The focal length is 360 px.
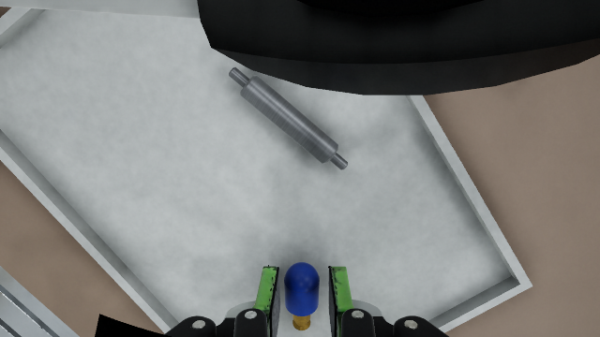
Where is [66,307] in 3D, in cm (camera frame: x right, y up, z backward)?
(-13.5, -8.0, -20.5)

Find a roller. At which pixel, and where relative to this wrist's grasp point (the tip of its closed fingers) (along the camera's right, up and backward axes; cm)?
(307, 136), offset (0.2, 7.5, 1.8)

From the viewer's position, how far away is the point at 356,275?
194 millimetres

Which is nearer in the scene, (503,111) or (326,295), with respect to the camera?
(503,111)

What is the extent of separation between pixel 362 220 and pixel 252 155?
0.216 ft

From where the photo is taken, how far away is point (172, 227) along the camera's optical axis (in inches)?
7.34

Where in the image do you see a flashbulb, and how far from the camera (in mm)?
[307, 287], 173 mm

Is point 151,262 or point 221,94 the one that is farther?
point 151,262

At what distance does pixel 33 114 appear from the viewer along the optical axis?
17.0 centimetres

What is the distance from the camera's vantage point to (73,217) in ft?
0.591

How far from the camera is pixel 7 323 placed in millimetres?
362

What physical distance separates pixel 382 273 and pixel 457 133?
8.4cm

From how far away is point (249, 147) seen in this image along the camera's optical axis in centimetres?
17.5

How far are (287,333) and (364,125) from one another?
12.7 cm

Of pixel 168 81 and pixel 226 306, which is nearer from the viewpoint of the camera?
pixel 168 81

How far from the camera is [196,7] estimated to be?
0.073 feet

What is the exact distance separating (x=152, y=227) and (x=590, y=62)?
23.0 centimetres

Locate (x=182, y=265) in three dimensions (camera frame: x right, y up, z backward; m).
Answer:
(-0.064, -0.053, -0.193)

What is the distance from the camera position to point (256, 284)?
0.196 metres
